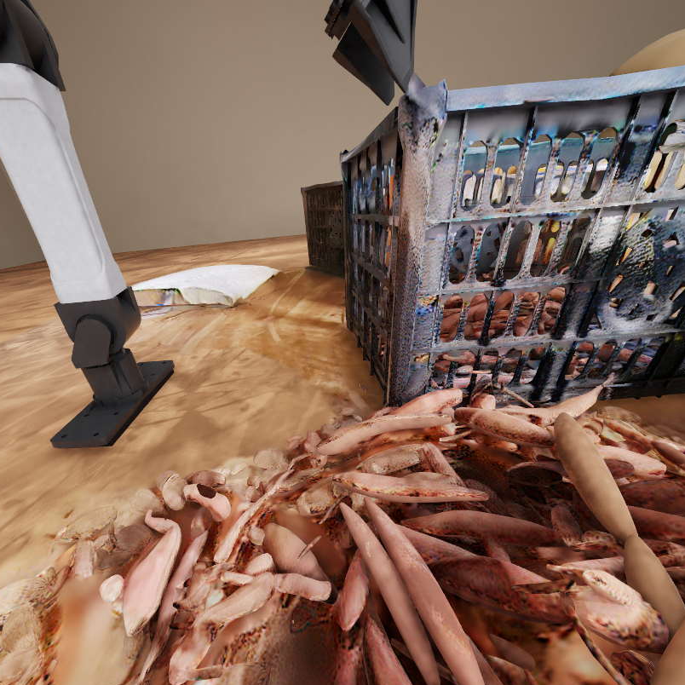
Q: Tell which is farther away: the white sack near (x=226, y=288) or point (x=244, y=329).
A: The white sack near (x=226, y=288) is deeper.
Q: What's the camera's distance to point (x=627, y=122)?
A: Maybe 265 mm.
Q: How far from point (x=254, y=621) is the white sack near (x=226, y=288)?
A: 766 mm or so.
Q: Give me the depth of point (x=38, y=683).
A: The depth is 123 mm.
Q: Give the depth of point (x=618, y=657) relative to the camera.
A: 96 mm.
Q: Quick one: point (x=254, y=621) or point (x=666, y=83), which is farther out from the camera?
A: Point (x=666, y=83) is farther.
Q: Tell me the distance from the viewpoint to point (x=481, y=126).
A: The depth is 249 mm.
